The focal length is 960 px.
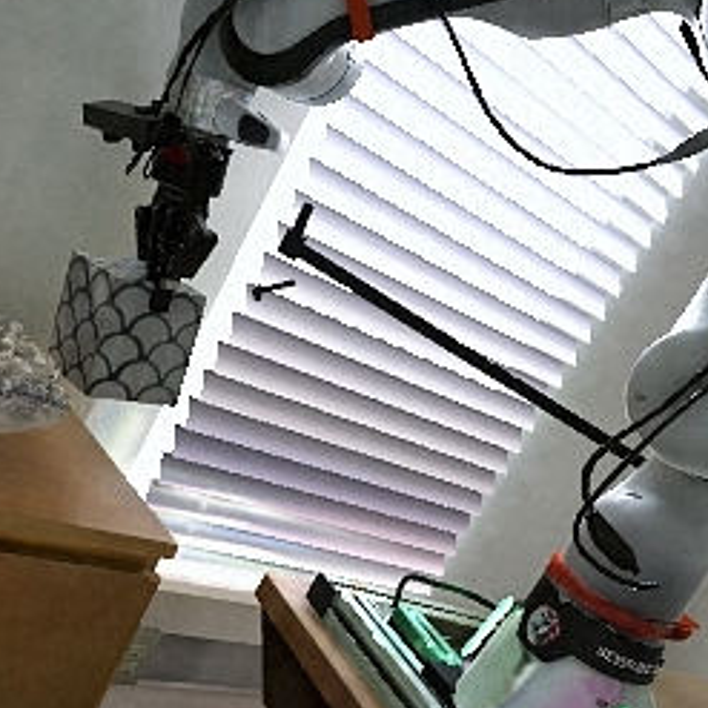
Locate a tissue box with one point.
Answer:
[104,302]

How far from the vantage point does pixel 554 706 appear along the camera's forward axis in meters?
0.782

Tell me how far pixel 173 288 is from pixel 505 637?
0.473m

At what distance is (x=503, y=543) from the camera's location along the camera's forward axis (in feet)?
7.172

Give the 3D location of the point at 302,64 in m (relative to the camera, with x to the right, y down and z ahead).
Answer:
(-0.045, -0.237, 0.839)

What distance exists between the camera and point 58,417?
2.937ft

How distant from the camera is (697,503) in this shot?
0.814 m

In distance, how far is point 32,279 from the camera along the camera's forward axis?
1333 millimetres

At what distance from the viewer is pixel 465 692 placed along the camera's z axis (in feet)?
2.727

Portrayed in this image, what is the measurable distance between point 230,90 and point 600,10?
0.330 metres

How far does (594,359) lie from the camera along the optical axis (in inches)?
81.85

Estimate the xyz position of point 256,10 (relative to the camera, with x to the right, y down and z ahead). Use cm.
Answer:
(-8.2, -27.6, 82.4)

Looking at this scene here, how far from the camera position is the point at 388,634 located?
0.930 meters
